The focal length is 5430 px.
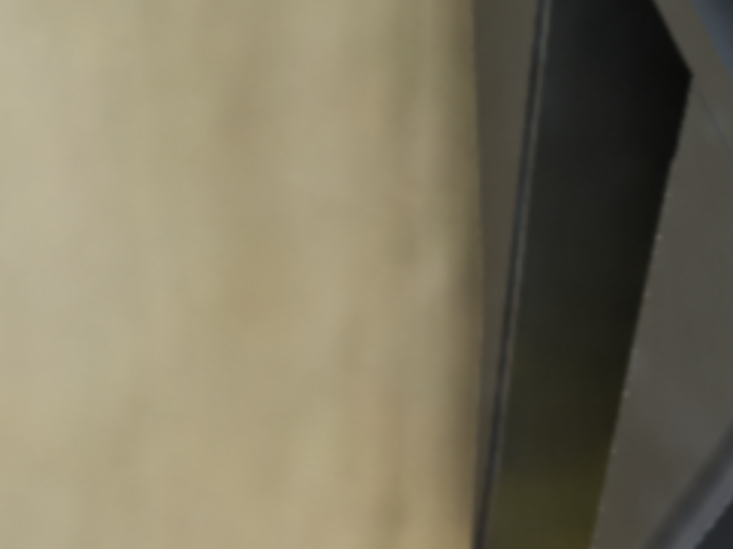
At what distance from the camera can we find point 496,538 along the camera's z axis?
439 millimetres

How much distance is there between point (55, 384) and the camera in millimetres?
428

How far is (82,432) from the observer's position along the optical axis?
1.411ft

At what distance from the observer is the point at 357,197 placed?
433 mm

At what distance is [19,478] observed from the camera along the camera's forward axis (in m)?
0.429

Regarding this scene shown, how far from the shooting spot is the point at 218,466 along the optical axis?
17.17 inches

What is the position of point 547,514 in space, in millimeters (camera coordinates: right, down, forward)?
(15, 19, 439)

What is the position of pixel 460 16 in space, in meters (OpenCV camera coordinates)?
(0.007, -0.021, 0.432)

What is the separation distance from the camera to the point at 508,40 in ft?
1.347

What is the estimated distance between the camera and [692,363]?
382 mm

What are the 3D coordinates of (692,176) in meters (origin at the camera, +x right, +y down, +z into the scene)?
(0.023, -0.007, 0.376)

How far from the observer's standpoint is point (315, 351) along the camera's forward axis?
436mm
